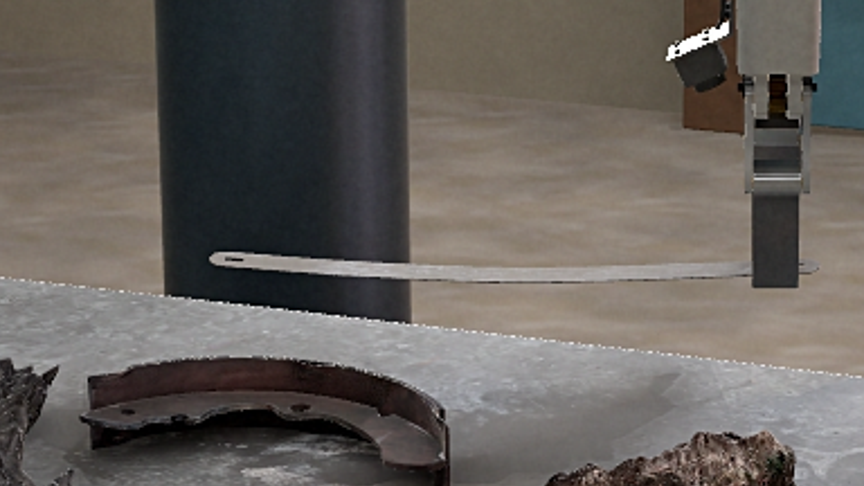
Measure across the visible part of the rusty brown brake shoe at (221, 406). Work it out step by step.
Real span: about 19.3 cm
Edges: (87, 389), (449, 437)
Span in pixels = sqrt((449 - 87)^2 + (437 - 389)^2) = 365 px
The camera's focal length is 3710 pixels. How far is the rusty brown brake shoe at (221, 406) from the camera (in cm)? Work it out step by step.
Depth = focal length * real span / span in pixels = 3710 * 19.3 / 365 = 196.2 cm
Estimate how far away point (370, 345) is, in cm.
205.4
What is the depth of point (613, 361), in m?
2.030
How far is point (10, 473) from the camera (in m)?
1.791
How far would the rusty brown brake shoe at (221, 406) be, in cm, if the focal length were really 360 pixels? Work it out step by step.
Depth = focal length * real span / span in pixels = 360 * 19.3 / 365 = 19.0 cm
